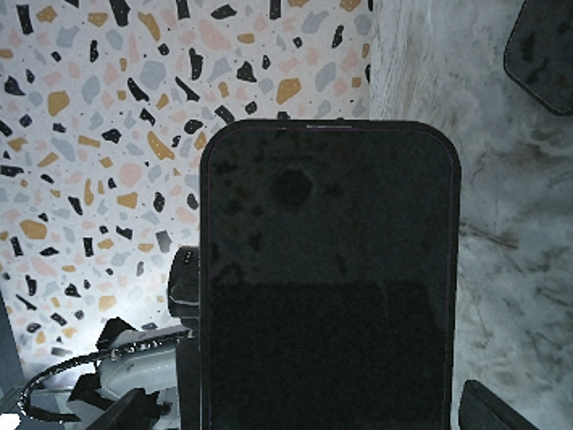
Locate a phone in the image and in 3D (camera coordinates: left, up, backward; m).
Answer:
(344,341), at (-0.017, -0.037, -0.093)

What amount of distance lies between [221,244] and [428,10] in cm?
35.9

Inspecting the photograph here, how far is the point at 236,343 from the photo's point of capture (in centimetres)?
9.4

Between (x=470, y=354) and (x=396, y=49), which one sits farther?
(x=396, y=49)

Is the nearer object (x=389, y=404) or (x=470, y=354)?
(x=389, y=404)

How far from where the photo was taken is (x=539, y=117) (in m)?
0.18

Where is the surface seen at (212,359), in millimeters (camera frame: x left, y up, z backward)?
(22, -42, -95)

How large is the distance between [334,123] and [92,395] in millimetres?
384

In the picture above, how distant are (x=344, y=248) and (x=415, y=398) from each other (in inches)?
1.97

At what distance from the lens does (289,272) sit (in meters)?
0.09

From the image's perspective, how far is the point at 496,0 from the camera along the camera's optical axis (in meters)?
0.21

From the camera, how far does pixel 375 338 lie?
93 millimetres

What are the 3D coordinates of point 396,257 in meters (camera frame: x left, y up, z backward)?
(-0.032, -0.012, -0.091)

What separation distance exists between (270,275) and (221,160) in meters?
0.04

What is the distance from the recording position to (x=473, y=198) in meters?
0.25

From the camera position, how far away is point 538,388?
19.4cm

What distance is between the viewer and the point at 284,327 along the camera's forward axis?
93 millimetres
